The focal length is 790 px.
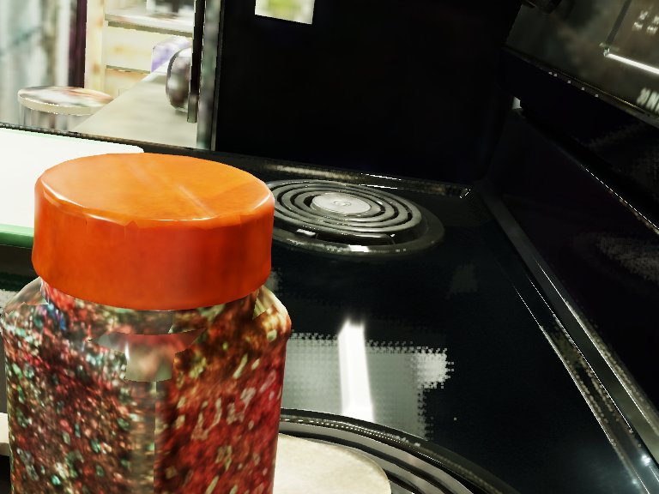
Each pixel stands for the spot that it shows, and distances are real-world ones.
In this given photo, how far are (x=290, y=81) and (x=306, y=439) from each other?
571mm

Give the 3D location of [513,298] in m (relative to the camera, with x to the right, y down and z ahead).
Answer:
(0.135, 0.038, 0.578)

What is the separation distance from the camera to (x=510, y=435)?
401 millimetres

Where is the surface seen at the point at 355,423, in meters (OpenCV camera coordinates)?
(0.013, 0.086, 0.383)

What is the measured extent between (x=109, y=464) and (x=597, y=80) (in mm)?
448

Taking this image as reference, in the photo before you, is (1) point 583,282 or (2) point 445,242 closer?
(1) point 583,282

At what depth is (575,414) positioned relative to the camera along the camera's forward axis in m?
0.430

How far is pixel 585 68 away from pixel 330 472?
0.367 metres

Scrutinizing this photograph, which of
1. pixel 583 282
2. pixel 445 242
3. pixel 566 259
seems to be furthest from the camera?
pixel 445 242

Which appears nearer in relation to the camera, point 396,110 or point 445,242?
point 445,242

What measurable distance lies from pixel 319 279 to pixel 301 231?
0.604 ft

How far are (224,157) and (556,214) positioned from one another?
352 mm

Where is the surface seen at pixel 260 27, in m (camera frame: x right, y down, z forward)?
(-0.073, -0.234, 0.836)

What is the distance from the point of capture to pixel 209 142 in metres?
0.877

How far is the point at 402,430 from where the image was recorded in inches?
15.40

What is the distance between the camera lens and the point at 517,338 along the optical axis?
1.683 feet

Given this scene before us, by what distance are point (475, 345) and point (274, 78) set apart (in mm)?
462

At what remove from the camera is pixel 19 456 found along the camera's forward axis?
0.659 feet

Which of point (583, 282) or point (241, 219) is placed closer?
point (241, 219)

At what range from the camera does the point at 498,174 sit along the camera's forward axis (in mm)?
789

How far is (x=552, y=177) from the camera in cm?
64.4

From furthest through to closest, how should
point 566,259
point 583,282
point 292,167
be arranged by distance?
point 292,167, point 566,259, point 583,282

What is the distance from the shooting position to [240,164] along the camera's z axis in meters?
0.808
